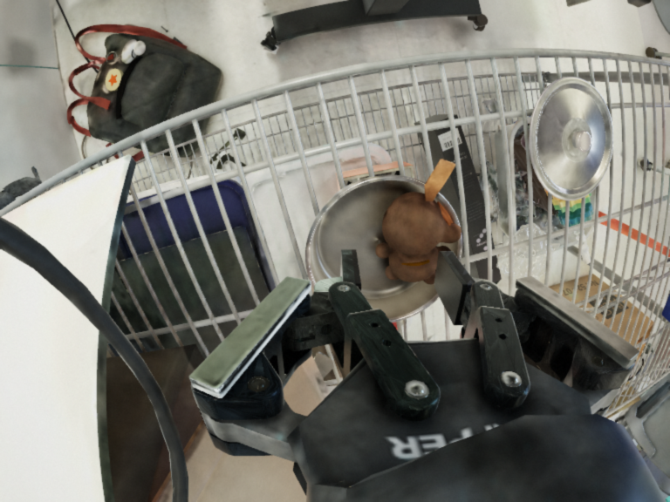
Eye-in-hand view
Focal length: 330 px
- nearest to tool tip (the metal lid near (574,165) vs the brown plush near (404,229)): the brown plush
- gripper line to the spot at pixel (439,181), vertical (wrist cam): 41 mm up
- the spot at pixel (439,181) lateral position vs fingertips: 26 mm right
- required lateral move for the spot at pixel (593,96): right
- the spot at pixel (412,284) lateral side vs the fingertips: right
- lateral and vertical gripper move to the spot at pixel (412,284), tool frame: 24 mm right, then 40 mm down
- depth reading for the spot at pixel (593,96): 186 mm
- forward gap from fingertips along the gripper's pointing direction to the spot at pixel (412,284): 52 mm
